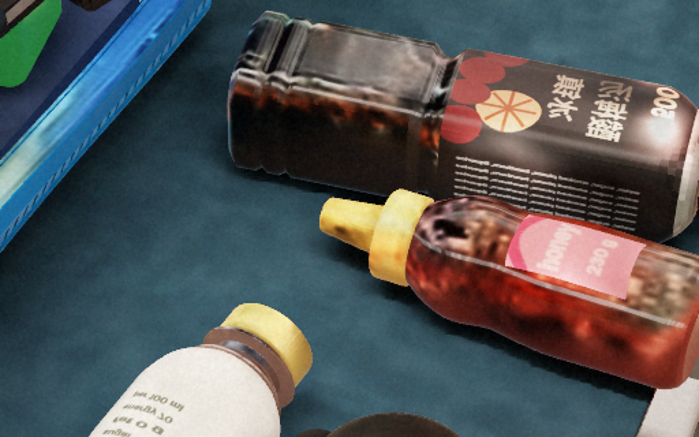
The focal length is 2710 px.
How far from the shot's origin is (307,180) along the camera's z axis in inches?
47.14

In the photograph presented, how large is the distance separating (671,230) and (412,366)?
0.128 meters

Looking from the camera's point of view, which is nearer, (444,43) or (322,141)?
(322,141)

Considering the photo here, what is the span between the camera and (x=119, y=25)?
122.1 centimetres

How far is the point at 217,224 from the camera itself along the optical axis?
118.6cm

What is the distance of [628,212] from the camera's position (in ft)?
3.789

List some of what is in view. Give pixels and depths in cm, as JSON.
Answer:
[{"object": "blue basket", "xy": [168, 25], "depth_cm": 113.6}, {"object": "dark red syrup bottle", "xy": [505, 257], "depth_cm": 111.7}]

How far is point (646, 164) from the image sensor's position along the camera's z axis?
1138mm

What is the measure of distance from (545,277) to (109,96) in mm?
193

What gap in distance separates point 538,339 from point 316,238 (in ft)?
0.395

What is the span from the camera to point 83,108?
3.611 feet

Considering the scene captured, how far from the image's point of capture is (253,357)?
1.072m

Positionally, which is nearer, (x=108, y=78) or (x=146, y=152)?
(x=108, y=78)

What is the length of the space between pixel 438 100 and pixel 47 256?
18.2 cm

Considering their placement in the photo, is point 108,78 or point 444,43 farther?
point 444,43

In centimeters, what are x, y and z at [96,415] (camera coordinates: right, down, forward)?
(-10.4, 8.1, 111.2)

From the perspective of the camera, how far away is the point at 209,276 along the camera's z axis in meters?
1.166

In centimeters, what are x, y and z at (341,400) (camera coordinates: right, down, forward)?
(-0.3, 7.5, 112.0)
